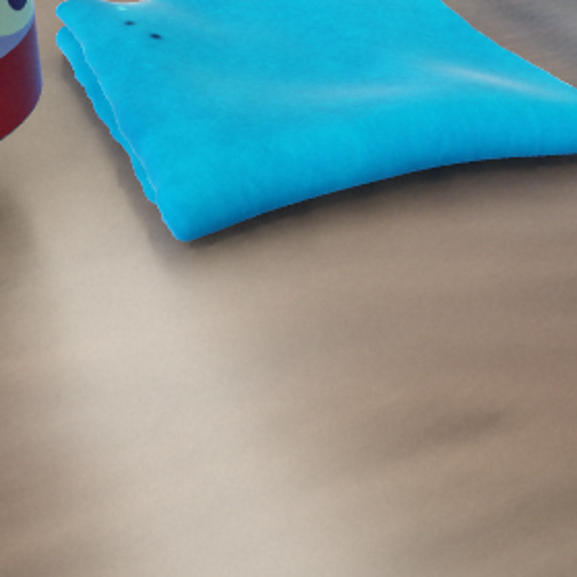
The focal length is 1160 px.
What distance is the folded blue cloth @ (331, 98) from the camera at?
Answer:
0.272 m
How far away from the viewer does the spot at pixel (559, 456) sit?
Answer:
0.204 m
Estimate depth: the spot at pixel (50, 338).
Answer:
0.228 m
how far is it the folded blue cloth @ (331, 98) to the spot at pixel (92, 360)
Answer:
0.090 m
